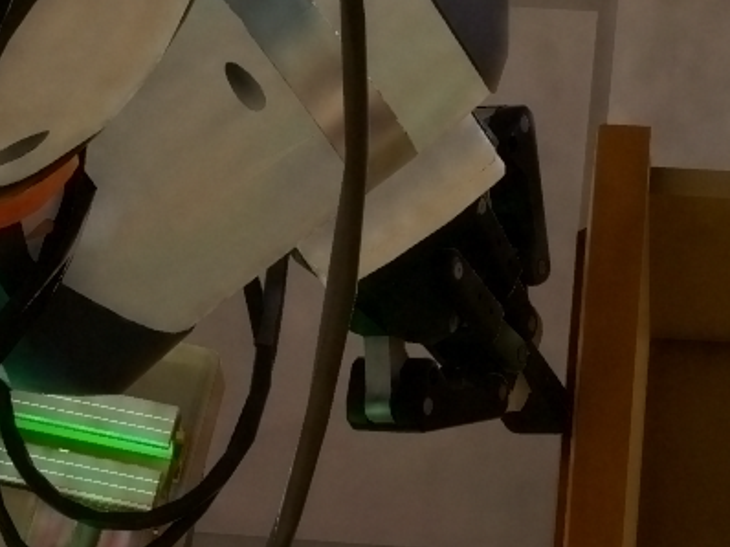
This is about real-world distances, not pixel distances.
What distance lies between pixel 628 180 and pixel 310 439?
2.442ft

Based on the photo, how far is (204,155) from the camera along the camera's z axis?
4.043ft

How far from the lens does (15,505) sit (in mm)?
1510

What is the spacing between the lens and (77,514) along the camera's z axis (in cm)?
138.1

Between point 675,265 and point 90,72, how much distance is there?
779 mm

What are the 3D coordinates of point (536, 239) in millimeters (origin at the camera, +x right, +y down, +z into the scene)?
(56, -11, 1507)

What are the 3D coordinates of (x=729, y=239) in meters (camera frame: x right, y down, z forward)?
(0.125, -0.012, 1.597)

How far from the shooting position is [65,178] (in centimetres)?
116.9

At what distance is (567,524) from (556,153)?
89.3 cm

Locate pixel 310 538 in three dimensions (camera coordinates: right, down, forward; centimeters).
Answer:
(-2.7, 13.2, 232.4)

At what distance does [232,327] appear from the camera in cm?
236.9

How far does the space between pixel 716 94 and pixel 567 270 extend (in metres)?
0.124

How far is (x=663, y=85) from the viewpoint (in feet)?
7.878

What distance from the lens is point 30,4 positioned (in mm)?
841

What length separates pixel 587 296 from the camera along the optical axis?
1532 millimetres

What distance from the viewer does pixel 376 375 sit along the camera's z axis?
1.446m
